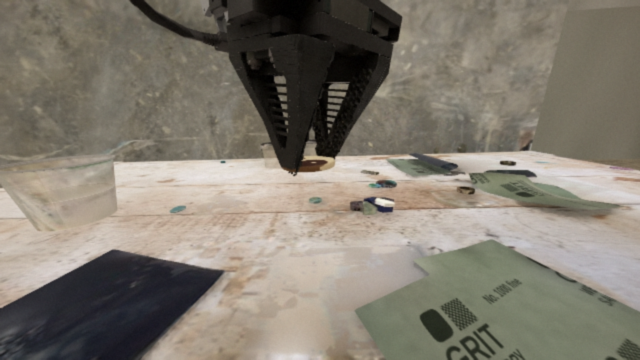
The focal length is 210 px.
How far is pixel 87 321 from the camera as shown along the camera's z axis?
0.385ft

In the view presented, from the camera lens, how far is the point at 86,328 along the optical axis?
0.113m

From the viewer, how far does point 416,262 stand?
0.503ft

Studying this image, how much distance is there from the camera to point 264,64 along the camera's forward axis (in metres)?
0.122

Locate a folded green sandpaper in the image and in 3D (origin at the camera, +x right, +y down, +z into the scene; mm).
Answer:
(426,165), at (220, -30, 441)

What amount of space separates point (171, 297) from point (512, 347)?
183 mm

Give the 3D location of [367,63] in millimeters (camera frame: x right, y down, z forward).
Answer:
(30, -74, 135)

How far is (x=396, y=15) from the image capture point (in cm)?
13.2

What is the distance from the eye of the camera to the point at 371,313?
0.116 meters

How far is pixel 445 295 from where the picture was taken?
127 millimetres

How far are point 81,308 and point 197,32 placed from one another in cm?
18.8

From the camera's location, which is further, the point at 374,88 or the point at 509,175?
the point at 509,175

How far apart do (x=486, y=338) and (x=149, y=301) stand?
185 mm

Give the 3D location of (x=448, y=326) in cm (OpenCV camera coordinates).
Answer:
(6.5, 7.4, 10.8)

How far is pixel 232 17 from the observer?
0.103 metres

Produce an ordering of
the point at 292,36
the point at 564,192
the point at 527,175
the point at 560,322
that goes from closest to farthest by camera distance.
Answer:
the point at 292,36, the point at 560,322, the point at 564,192, the point at 527,175

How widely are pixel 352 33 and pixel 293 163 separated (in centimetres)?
7.8

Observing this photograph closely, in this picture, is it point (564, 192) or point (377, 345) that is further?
point (564, 192)

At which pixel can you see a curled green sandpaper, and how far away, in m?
[499, 180], 0.298 m
